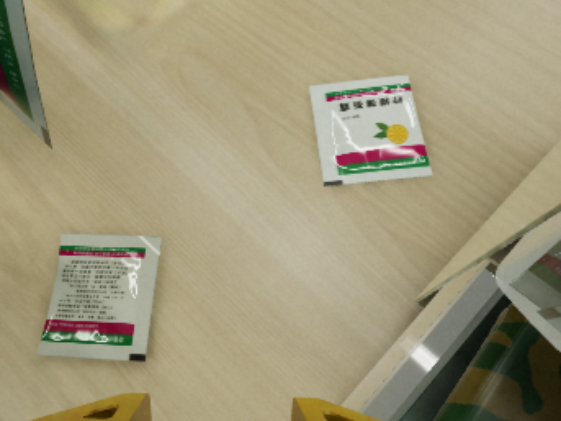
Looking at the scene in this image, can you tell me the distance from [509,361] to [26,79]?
21.0cm

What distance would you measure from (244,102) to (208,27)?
79 mm

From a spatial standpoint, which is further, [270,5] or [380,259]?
[270,5]

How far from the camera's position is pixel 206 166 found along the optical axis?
0.30 meters

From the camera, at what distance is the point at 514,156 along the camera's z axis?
0.996ft

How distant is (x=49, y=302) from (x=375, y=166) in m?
0.23

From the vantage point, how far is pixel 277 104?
320mm

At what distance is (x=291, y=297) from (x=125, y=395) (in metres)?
0.19

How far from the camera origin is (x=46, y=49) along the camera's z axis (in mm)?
341

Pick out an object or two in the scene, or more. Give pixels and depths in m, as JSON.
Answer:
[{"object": "white storage box", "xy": [525, 253], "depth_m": 0.144}]

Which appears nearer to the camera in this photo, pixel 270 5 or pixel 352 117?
pixel 352 117

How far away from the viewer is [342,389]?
241 mm

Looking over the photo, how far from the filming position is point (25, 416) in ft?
0.75

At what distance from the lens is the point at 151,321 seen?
25.3 centimetres

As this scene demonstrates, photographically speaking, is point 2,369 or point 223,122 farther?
point 223,122

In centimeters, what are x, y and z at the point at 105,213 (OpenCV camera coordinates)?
(-12.1, 0.2, 28.2)

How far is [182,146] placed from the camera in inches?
11.99

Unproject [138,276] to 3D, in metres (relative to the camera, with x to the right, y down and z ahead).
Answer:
(-0.091, 0.042, 0.260)
